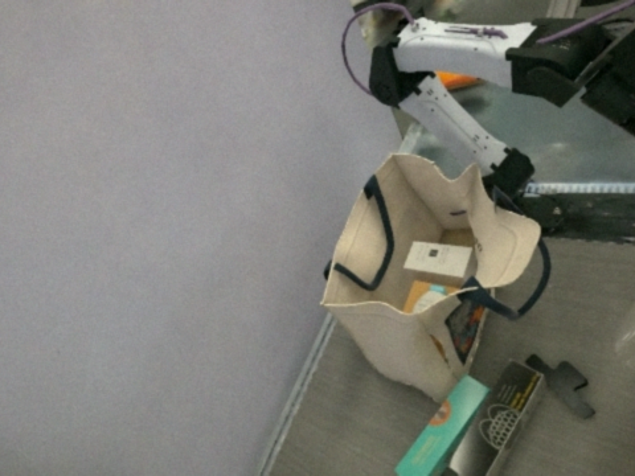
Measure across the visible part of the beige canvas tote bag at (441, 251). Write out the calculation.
True size ~ 31.5 cm
Edges: (357, 343), (499, 189)
Apparent size = sqrt((499 - 357)**2 + (343 - 189)**2) = 209 px
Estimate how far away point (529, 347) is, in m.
0.622
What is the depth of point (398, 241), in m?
0.745
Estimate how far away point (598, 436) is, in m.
0.519
